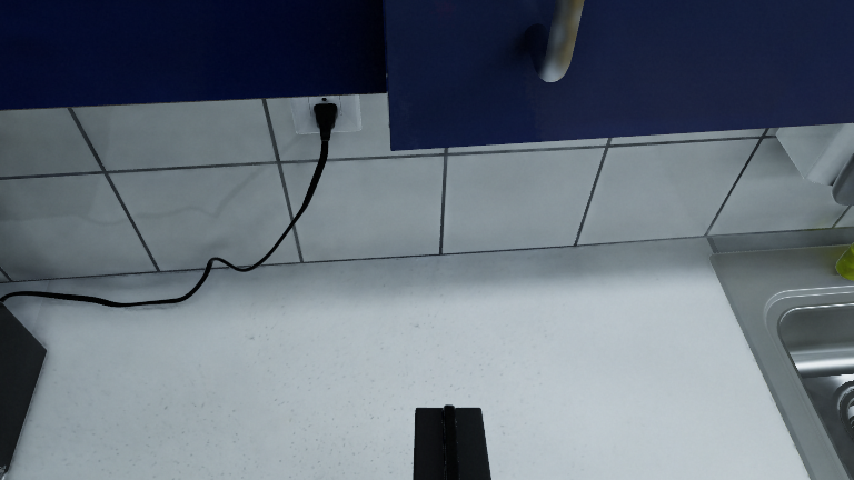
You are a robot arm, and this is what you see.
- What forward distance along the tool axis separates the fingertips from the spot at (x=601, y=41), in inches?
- Around 5.2 inches
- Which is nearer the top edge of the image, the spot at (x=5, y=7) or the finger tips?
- The spot at (x=5, y=7)
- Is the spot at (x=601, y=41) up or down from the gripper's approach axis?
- Up
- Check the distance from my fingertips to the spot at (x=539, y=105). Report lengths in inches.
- Around 6.0 inches
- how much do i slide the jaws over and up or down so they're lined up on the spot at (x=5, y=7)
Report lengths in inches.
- Left: 5.9 inches, up: 2.9 inches
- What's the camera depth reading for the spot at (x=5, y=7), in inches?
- Around 8.5 inches
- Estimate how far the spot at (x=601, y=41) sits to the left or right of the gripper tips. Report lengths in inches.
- Right: 2.2 inches
